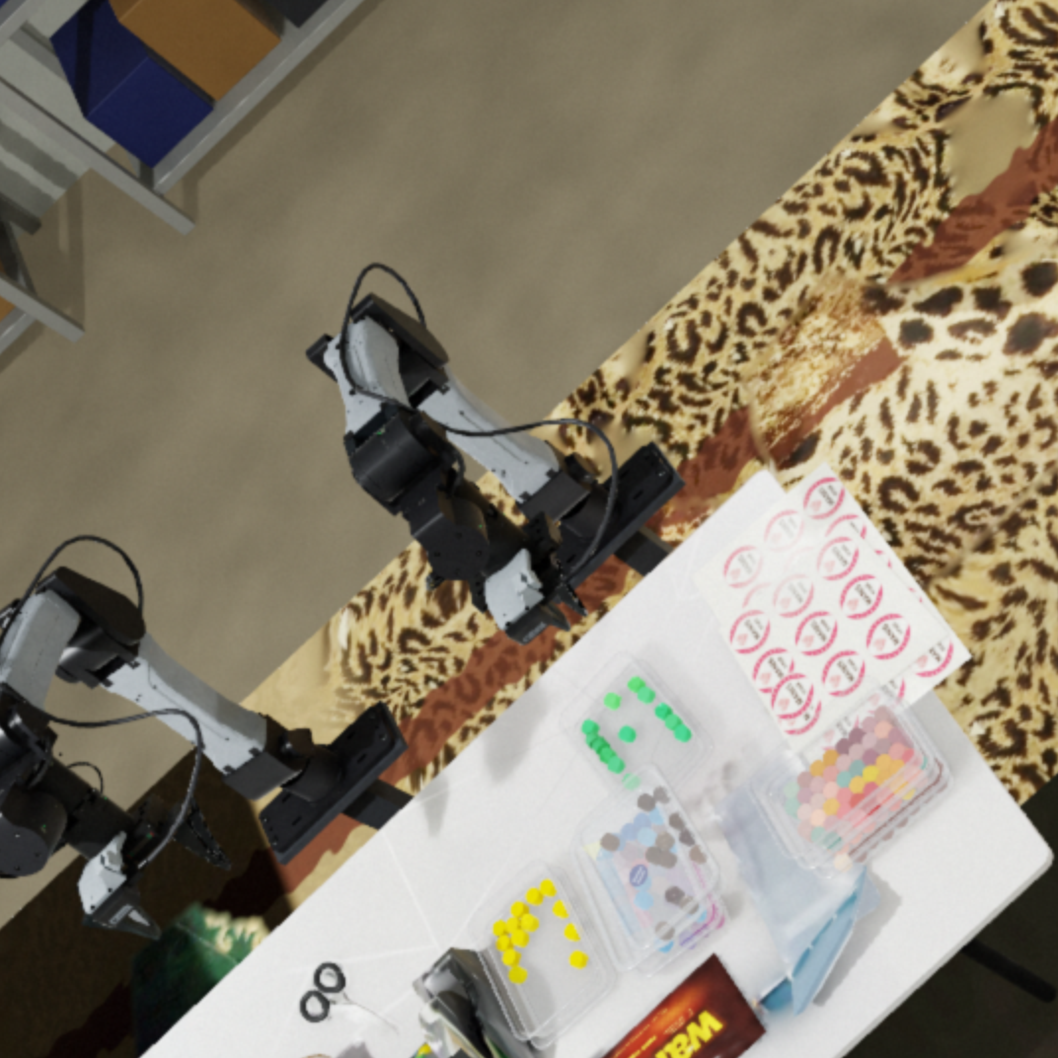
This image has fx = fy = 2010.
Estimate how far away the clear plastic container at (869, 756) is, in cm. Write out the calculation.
Actual size: about 16.9 cm
Edges: (767, 825), (900, 714)
Size in pixels = sqrt((900 - 767)^2 + (825 - 714)^2) = 173 px
Distance from the camera = focal length * actual size / size in pixels = 2010 * 16.9 / 173 = 196.4 cm
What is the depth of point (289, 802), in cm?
242.4
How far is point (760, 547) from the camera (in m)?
2.258
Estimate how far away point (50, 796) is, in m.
1.913
